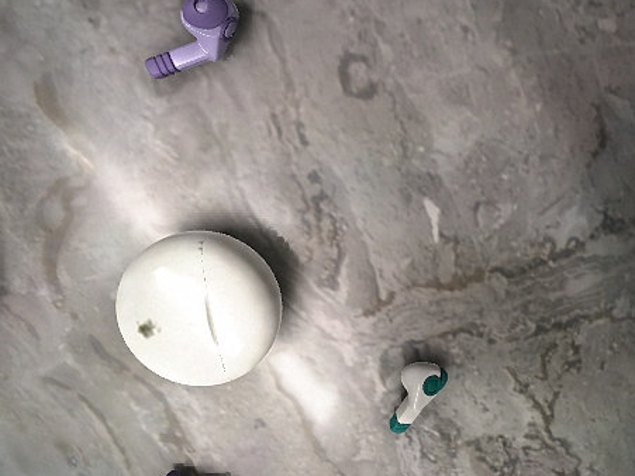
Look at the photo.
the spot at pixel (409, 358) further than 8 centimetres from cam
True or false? True.
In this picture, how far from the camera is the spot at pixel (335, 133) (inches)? Approx. 4.8 inches.
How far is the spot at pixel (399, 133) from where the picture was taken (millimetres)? Approx. 121 millimetres.
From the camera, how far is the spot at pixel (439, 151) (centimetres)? Approx. 12.1 centimetres.
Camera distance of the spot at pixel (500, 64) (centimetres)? Approx. 11.5 centimetres.
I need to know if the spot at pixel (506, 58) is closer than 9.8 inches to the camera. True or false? True.
